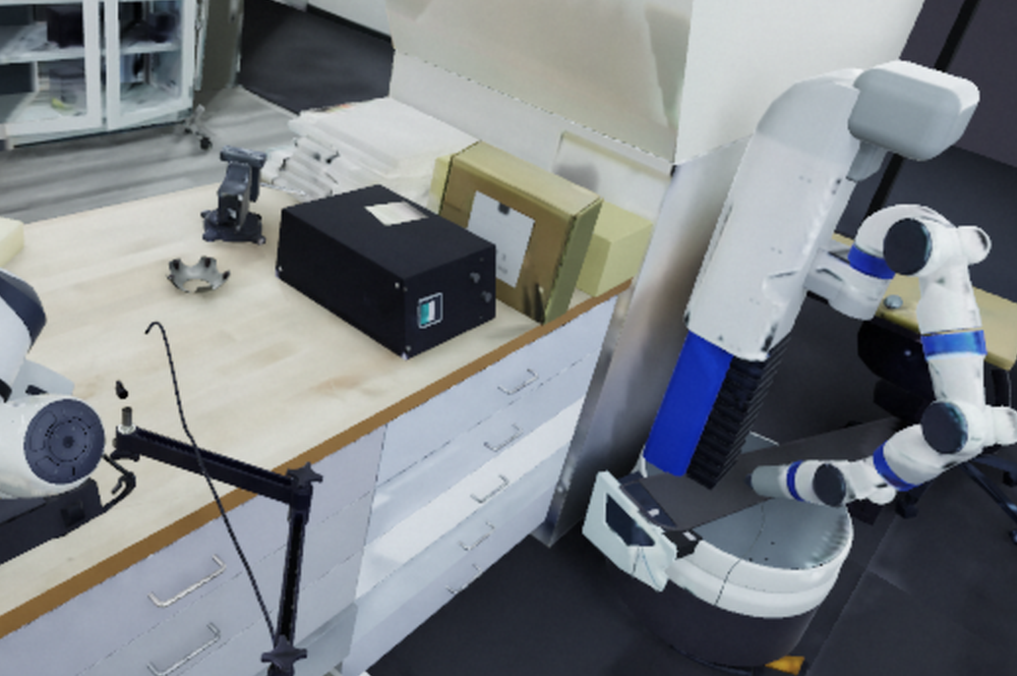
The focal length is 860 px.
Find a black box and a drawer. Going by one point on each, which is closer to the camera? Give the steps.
Black box: at (408, 285), depth ≈ 144.1 cm
Drawer: at (75, 639), depth ≈ 104.8 cm
Comparison: 104.8 < 144.1
Closer to the camera: drawer
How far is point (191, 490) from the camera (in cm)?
113.5
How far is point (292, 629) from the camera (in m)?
0.842
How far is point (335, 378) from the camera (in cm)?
140.7
